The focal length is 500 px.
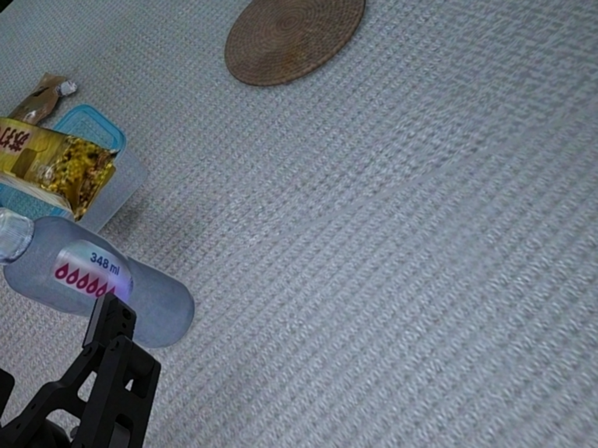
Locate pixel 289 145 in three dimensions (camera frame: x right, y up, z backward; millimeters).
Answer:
(-9, 71, -449)

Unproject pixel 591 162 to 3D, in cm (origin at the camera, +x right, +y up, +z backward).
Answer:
(19.0, 4.0, -32.3)

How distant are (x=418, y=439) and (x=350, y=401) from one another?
4.8cm

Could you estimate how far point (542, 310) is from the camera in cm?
29.5

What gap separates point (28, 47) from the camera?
0.81m

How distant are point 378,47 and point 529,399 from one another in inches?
12.67

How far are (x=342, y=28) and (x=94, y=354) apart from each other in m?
0.38

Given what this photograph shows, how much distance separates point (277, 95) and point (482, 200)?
0.23 m

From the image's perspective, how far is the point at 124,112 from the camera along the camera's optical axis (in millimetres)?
595

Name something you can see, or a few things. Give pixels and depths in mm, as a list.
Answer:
- yellow snack package [36,152]: 429 mm
- brown spouted pouch [36,111]: 666 mm

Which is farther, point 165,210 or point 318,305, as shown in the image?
point 165,210

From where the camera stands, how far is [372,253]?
0.36 m

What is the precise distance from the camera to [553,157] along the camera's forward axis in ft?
1.10

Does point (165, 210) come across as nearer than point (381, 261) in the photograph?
No

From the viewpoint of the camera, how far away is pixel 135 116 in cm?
58.0

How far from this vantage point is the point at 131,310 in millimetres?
267

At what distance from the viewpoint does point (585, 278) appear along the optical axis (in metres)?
0.29

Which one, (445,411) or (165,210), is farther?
(165,210)
